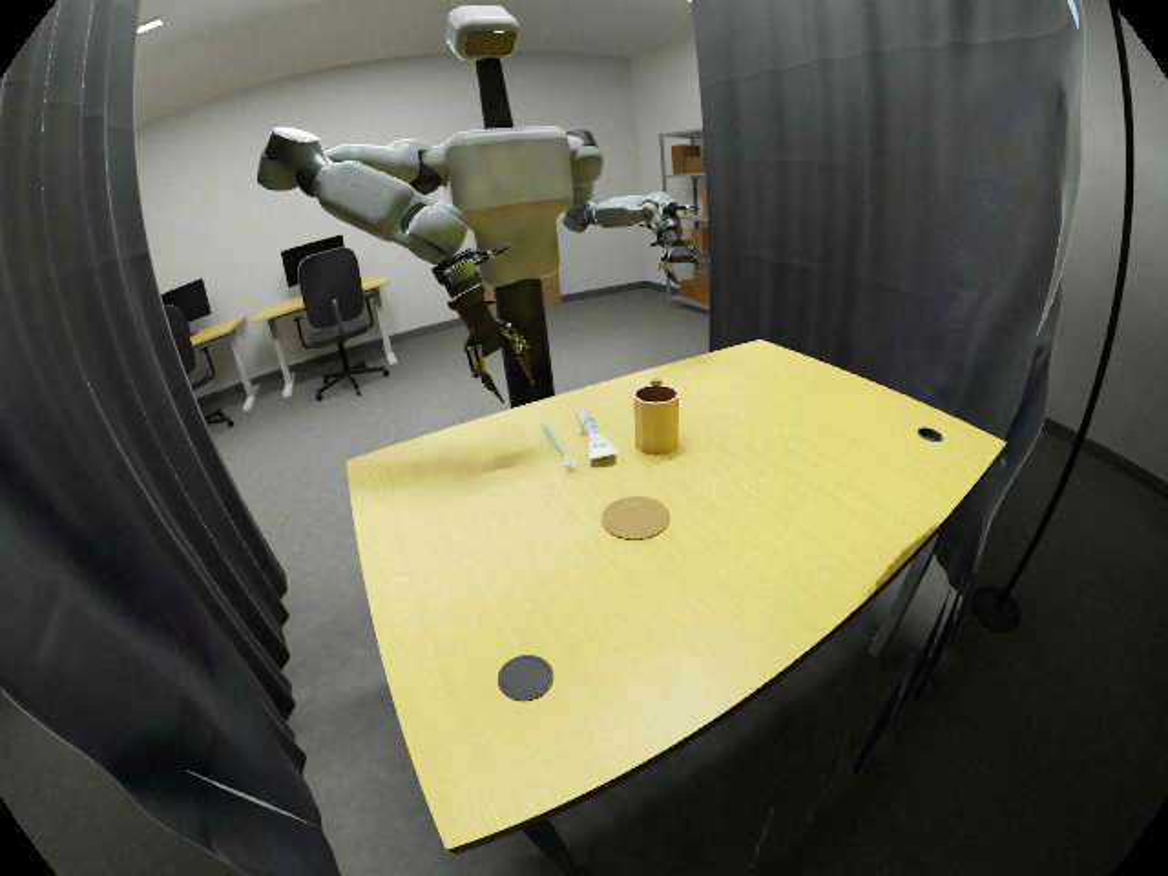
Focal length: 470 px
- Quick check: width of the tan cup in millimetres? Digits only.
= 79
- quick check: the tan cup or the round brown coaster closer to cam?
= round brown coaster
